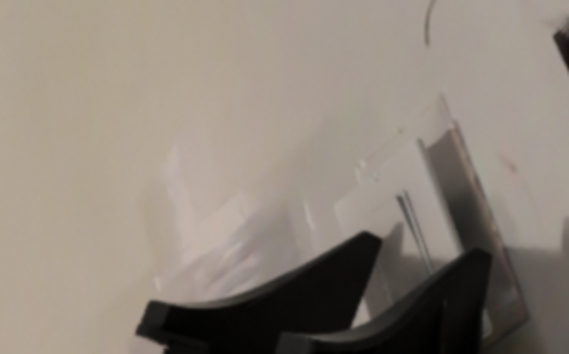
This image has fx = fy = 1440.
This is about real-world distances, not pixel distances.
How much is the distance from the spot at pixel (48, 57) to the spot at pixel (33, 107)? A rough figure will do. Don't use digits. Four centimetres
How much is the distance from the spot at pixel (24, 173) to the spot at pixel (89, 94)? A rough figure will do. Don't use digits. Nine centimetres
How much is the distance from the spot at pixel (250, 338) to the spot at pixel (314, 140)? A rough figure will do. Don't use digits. Nineteen centimetres
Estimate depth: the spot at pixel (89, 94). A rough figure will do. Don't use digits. One hundred one centimetres
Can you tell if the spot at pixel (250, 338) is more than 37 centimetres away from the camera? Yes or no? Yes
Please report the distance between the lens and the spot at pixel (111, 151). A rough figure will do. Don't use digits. Ninety-eight centimetres
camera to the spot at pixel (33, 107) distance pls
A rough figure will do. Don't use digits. One hundred six centimetres
